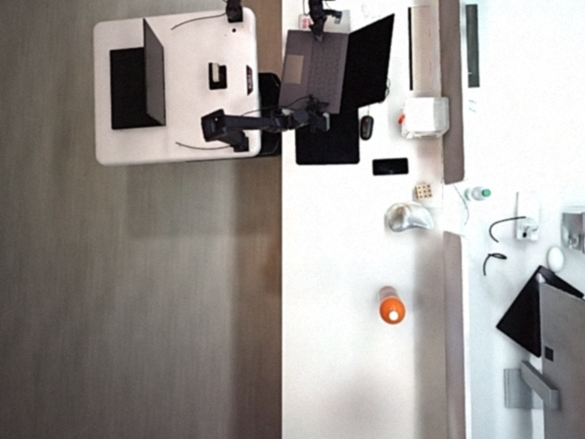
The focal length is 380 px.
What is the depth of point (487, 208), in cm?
159.8
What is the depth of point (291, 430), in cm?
162.9
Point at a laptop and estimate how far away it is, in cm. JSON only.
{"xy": [128, 89], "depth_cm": 175.0}
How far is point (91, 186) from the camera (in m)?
2.563
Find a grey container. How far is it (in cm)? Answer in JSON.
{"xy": [583, 229], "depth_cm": 140.7}
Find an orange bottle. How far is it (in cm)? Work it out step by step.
Position in the image: (394, 311)
Edge pixels: (379, 311), (401, 300)
Size in pixels = sqrt((401 - 379)^2 + (311 - 300)^2) = 25 px
Physical size ≈ 9.0 cm
Depth = focal length * physical size / size in pixels = 380 * 9.0 / 25 = 136.8 cm
